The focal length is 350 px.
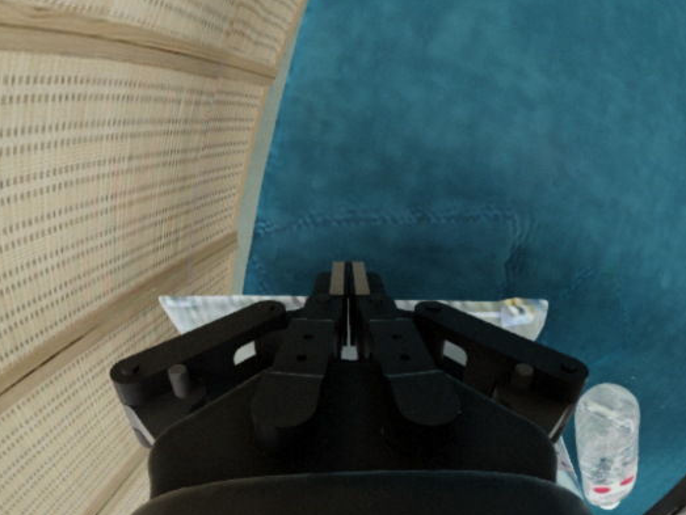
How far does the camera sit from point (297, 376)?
67 millimetres

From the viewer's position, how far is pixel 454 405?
5.8 cm

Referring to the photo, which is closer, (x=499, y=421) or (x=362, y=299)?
(x=499, y=421)

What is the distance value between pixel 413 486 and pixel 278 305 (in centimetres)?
9.0

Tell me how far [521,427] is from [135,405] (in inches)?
3.50

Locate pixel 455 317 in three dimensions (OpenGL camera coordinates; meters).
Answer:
(0.035, -0.019, -0.104)

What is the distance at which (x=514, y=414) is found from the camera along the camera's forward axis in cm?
6.5

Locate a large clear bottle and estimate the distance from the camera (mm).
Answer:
(613,405), 229 mm

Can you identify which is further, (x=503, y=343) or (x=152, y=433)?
(x=503, y=343)

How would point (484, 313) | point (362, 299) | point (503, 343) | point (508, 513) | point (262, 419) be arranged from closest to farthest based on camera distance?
point (508, 513), point (262, 419), point (503, 343), point (362, 299), point (484, 313)

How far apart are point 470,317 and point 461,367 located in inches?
0.77

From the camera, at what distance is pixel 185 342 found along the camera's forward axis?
0.088 meters

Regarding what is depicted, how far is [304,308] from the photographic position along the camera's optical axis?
0.110 meters

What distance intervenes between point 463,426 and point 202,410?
5.5 centimetres

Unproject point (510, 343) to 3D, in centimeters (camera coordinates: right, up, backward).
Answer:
(4.7, -2.5, -8.8)

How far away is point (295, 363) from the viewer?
0.075 meters

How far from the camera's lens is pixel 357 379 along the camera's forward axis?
0.259ft

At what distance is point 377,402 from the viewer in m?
0.071
